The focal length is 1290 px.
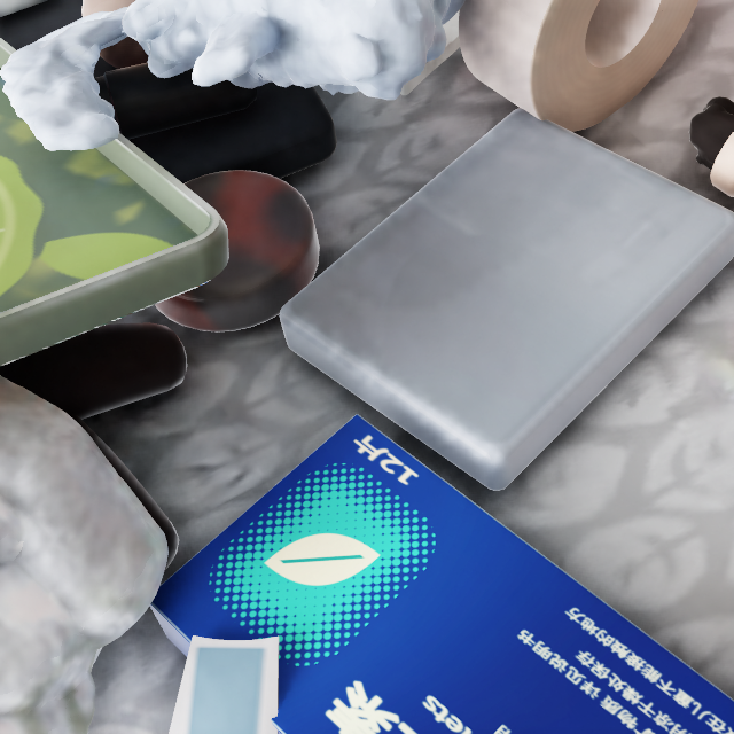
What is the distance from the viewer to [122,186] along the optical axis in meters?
0.247

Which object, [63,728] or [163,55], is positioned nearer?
[63,728]

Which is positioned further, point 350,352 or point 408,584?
point 350,352

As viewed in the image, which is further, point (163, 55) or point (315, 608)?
point (163, 55)

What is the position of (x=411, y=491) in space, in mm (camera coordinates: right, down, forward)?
(8, 22, 231)

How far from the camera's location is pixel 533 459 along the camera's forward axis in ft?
0.808

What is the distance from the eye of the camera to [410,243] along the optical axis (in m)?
0.270

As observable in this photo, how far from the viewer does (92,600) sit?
8.17 inches

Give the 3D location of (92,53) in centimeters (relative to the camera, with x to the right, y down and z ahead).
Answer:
(-5.5, -6.3, 26.0)

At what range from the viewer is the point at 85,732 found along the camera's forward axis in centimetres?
21.3

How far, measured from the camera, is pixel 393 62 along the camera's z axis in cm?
24.8

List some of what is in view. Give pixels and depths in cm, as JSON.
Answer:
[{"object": "grey plastic case", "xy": [593, 244], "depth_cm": 26.3}]

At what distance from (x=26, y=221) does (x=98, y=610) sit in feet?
0.247

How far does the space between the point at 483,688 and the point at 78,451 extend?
76mm

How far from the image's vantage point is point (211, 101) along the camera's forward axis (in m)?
0.296

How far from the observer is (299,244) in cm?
27.5

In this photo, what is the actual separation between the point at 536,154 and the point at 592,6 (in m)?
0.033

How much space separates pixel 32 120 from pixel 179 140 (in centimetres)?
6.7
